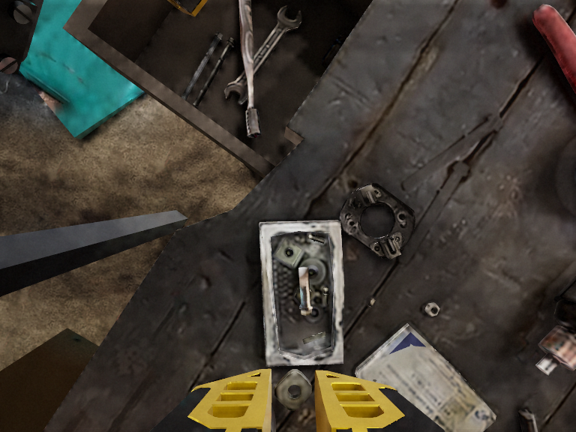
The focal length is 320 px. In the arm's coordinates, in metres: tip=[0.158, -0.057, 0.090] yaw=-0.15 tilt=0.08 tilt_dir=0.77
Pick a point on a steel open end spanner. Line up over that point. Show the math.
Steel open end spanner: pixel (286, 25)
Spot straight below the gripper: (287, 330)
Offset right in the picture ≈ 0.003 m
Offset up in the picture ≈ 0.239 m
Picture right, in the arm's axes = (cos(yaw), sin(yaw)) = (cos(-0.15), sin(-0.15)) = (0.989, -0.149)
Picture up, in the arm's axes = (-sin(yaw), cos(yaw)) = (0.149, 0.989)
Move = offset right * picture right + offset up * picture up = 0.003 * (0.989, -0.149) + 0.239 * (0.149, 0.989) = (0.039, 0.236) m
Goal = tip + move = (0.158, -0.057) + (0.039, 0.236) = (0.197, 0.179) m
Distance to move = sqrt(0.039^2 + 0.236^2) = 0.239 m
Lined up before the move (within 0.02 m)? 0.239 >= 0.02, so no
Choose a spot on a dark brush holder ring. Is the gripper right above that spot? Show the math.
Dark brush holder ring: pixel (393, 242)
Spot straight below the gripper: (287, 330)
Offset right in the picture ≈ 0.063 m
Offset up in the picture ≈ 0.054 m
Picture right, in the arm's axes = (cos(yaw), sin(yaw)) = (cos(-0.15), sin(-0.15)) = (0.989, -0.149)
Picture up, in the arm's axes = (-sin(yaw), cos(yaw)) = (0.149, 0.989)
Move = offset right * picture right + offset up * picture up = 0.063 * (0.989, -0.149) + 0.054 * (0.149, 0.989) = (0.070, 0.044) m
Goal = tip + move = (0.158, -0.057) + (0.070, 0.044) = (0.228, -0.013) m
Distance to move = sqrt(0.070^2 + 0.044^2) = 0.083 m
Lined up (within 0.02 m)? 0.083 >= 0.02, so no
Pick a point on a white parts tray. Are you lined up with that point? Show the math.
White parts tray: pixel (292, 325)
Spot straight below the gripper: (287, 330)
Offset right in the picture ≈ 0.002 m
Offset up in the picture ≈ 0.004 m
Picture right, in the arm's axes = (cos(yaw), sin(yaw)) = (cos(-0.15), sin(-0.15)) = (0.989, -0.149)
Picture up, in the arm's axes = (-sin(yaw), cos(yaw)) = (0.149, 0.989)
Move = offset right * picture right + offset up * picture up = 0.002 * (0.989, -0.149) + 0.004 * (0.149, 0.989) = (0.003, 0.004) m
Goal = tip + move = (0.158, -0.057) + (0.003, 0.004) = (0.161, -0.053) m
Distance to move = sqrt(0.003^2 + 0.004^2) = 0.005 m
Lined up (within 0.02 m)? 0.005 < 0.02, so yes
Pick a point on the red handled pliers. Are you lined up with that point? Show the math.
Red handled pliers: pixel (546, 14)
Spot straight below the gripper: (287, 330)
Offset right in the picture ≈ 0.148 m
Offset up in the picture ≈ 0.186 m
Picture right, in the arm's axes = (cos(yaw), sin(yaw)) = (cos(-0.15), sin(-0.15)) = (0.989, -0.149)
Picture up, in the arm's axes = (-sin(yaw), cos(yaw)) = (0.149, 0.989)
Move = offset right * picture right + offset up * picture up = 0.148 * (0.989, -0.149) + 0.186 * (0.149, 0.989) = (0.174, 0.162) m
Goal = tip + move = (0.158, -0.057) + (0.174, 0.162) = (0.332, 0.105) m
Distance to move = sqrt(0.174^2 + 0.162^2) = 0.238 m
Lined up (within 0.02 m)? 0.238 >= 0.02, so no
